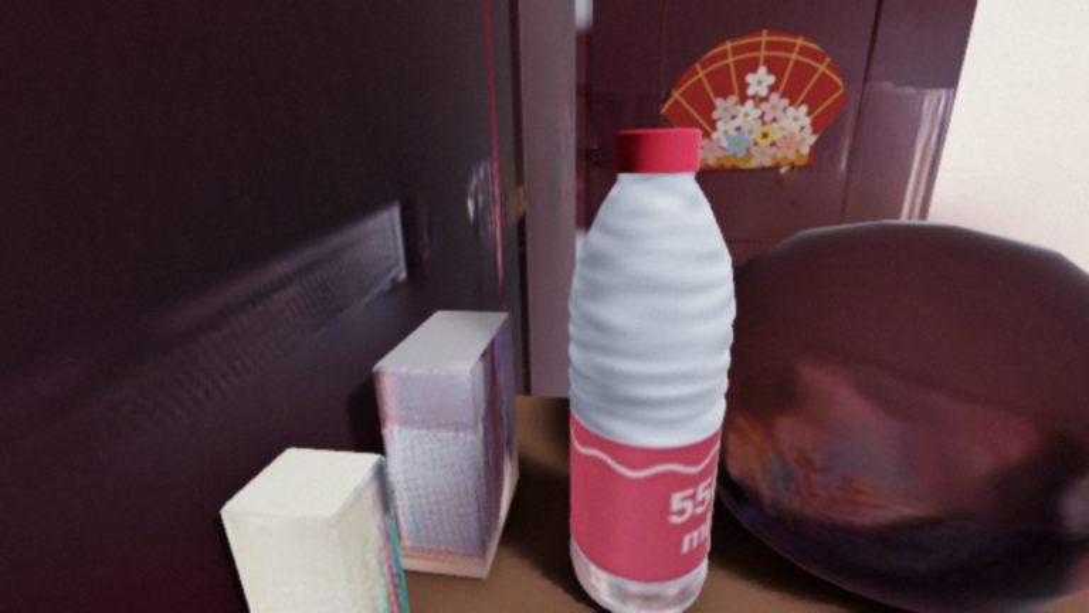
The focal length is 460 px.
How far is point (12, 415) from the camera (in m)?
0.098
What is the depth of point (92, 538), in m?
0.113
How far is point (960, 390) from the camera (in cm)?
15.7
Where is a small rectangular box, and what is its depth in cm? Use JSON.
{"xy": [470, 447], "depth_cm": 19.9}
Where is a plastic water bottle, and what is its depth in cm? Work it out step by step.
Location: (637, 393)
Edges: (568, 392), (725, 392)
Size in the image = 725 - 568 = 157 px
Actual size ~ 6.1 cm
Depth = focal length * actual size / size in the image = 460 * 6.1 / 157 = 17.9 cm
